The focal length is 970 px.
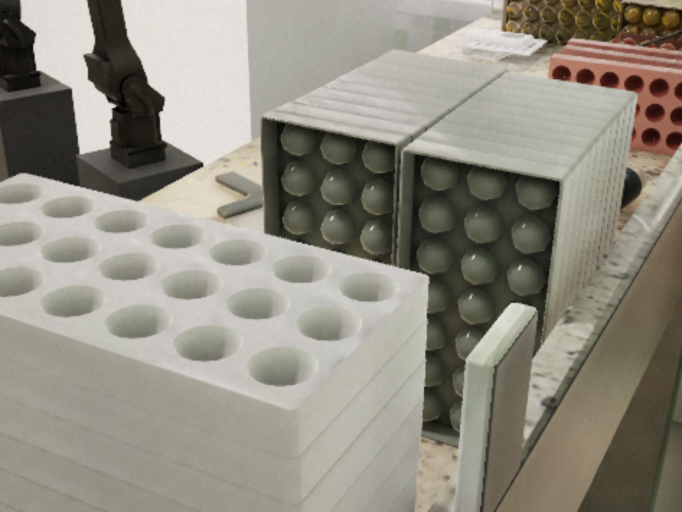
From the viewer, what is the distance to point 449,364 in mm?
865

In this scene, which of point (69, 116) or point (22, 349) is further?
point (69, 116)

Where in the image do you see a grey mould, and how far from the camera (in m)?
(613, 100), 0.893 m

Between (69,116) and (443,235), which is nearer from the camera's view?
(443,235)

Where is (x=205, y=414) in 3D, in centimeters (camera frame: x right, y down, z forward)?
(-5.7, 6.7, 41.2)

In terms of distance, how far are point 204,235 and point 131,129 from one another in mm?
964

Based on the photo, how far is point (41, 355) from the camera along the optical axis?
0.45m

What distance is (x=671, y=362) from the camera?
4.944ft

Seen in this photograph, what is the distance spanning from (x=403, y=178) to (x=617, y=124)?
219 mm

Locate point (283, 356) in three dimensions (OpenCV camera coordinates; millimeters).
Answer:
(-25, 45, 431)

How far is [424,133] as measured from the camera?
806 millimetres

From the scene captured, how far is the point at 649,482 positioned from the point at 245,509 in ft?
4.40

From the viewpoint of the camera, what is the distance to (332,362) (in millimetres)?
418

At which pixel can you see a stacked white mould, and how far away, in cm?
(120, 322), 45.9 cm

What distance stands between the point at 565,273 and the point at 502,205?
3.30 inches

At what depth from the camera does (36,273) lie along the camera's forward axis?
49.3cm

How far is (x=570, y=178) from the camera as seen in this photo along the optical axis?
73.7cm

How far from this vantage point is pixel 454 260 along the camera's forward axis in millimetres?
818
